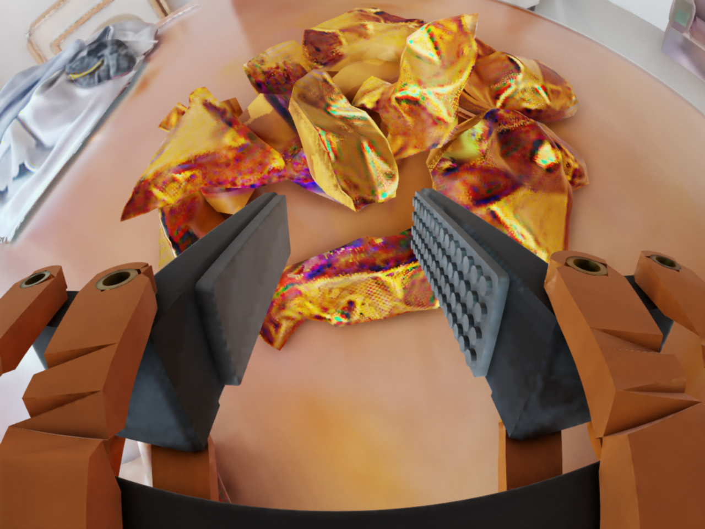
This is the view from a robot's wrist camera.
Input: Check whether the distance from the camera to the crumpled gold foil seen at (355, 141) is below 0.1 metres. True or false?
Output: False.
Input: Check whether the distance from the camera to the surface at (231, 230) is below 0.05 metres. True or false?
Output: False.
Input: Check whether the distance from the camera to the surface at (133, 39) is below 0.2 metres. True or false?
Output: False.
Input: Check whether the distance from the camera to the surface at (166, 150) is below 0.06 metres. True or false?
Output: False.
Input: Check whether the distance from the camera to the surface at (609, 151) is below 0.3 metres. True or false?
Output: True.
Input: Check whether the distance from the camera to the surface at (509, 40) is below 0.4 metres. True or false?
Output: True.
